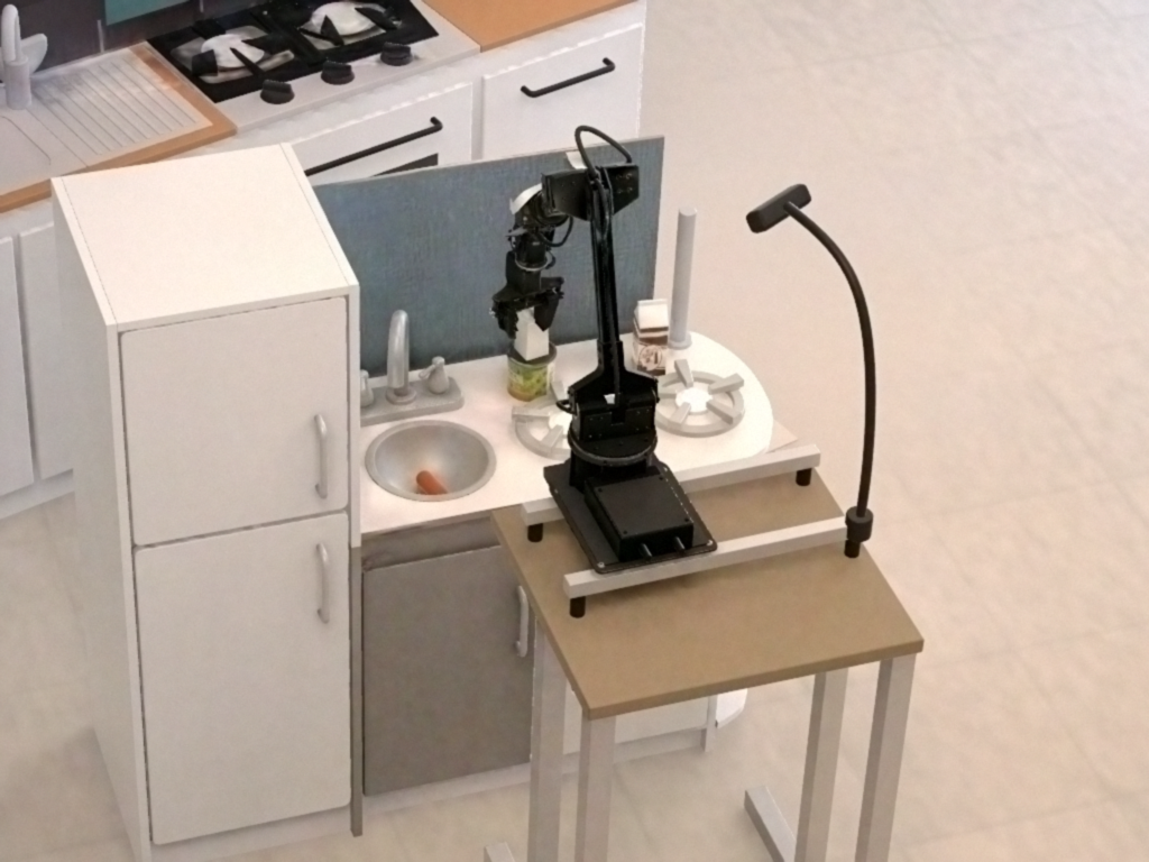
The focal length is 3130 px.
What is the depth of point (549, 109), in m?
4.764
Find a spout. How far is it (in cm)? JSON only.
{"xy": [394, 381], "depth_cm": 383.5}
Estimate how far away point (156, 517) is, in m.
3.638
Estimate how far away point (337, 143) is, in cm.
453.8
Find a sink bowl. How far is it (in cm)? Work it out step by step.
Position in the image: (395, 474)
Opposite edges: (364, 460), (497, 460)
Apparent span = 497 − 364 = 133 px
True span ≈ 16.4 cm
Depth = focal length × true span / apparent span = 3130 × 16.4 / 133 = 386.0 cm
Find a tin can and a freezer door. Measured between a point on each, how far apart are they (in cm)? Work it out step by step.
Tin can: pixel (526, 376), depth ≈ 396.3 cm
Freezer door: pixel (279, 384), depth ≈ 358.1 cm
Offset across the image ≈ 27.7 cm
Depth offset = 396.3 − 358.1 = 38.2 cm
Distance = √(offset across the image² + depth offset²) = √(27.7² + 38.2²) = 47.2 cm
